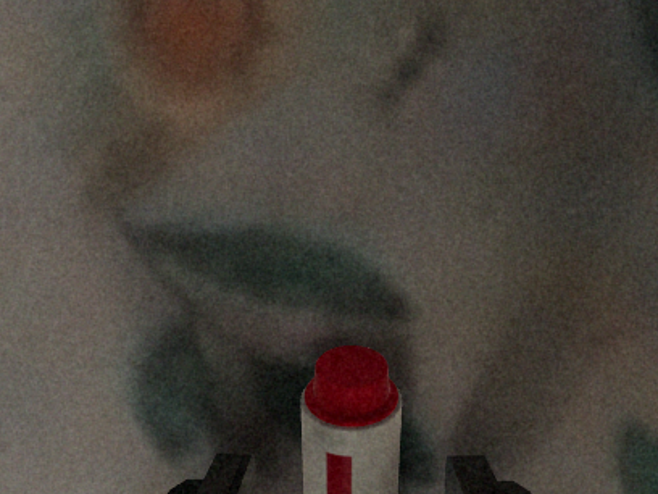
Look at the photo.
Query: What is the depth value of the spot at pixel [276, 121], in mm? Tell me briefly.
Result: The spot at pixel [276, 121] sits about 127 mm away.
Query: How far apart are the spot at pixel [513, 444] and the spot at pixel [16, 351] in real space, point to point, in mm? Tell me briefly.
Result: Roughly 94 mm in a straight line.
Query: Can you tell how far the spot at pixel [16, 351] is from the camera, in mm? Tell me briefly.
Result: It's roughly 148 mm from the lens.
Query: The spot at pixel [536, 170] and the spot at pixel [2, 443]: how much farther off is the second one, in mm? Tell me briefly.
Result: By about 29 mm.
Query: Can you estimate how far the spot at pixel [283, 234] is from the spot at pixel [276, 121], in mm? Tell me briefly.
Result: Best guess: 19 mm.
Query: Depth estimate for the spot at pixel [513, 444], please. Give it in mm. Tell me briefly.
Result: 156 mm from the camera.
